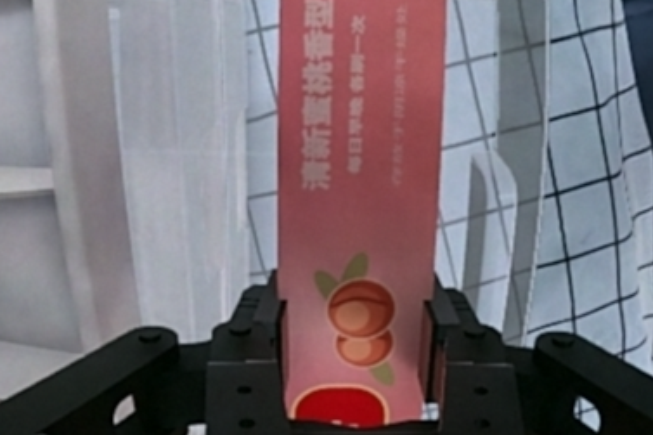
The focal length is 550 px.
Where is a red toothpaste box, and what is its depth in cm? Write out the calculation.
Position in the image: (340, 331)
Endpoints: (277, 199), (438, 202)
Size in pixels = sqrt((438 - 277)**2 + (202 - 199)**2) = 161 px
Real size ~ 3.7 cm
Depth = focal length * real size / size in pixels = 550 * 3.7 / 161 = 12.6 cm
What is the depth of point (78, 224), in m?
0.12
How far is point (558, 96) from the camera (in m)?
0.33
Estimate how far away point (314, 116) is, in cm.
12.3
